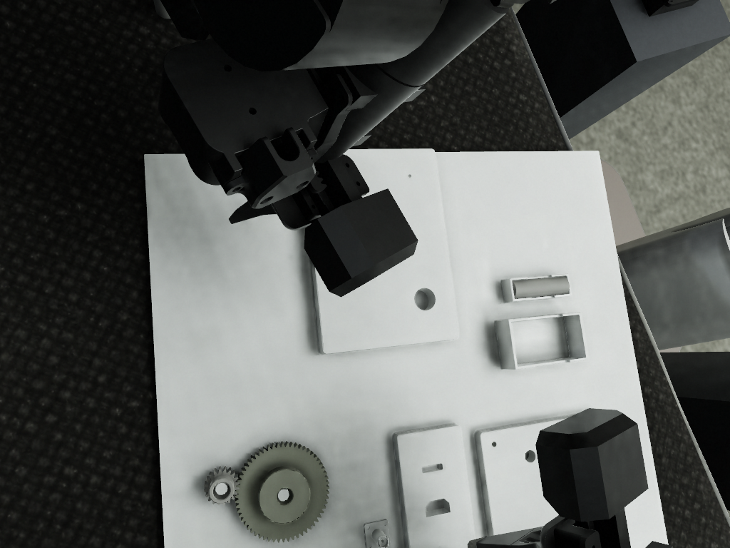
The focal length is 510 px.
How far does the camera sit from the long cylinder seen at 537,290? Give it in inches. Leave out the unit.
16.0
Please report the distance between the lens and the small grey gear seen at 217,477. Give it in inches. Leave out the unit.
12.9
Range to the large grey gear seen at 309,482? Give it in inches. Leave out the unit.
13.5
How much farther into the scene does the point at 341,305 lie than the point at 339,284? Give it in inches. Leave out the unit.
4.4
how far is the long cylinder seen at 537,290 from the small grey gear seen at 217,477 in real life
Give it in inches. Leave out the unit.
10.7
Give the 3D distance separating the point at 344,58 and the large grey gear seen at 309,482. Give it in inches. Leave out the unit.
11.1
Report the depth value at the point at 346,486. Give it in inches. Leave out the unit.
14.2
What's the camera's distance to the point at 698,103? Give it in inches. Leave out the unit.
62.0
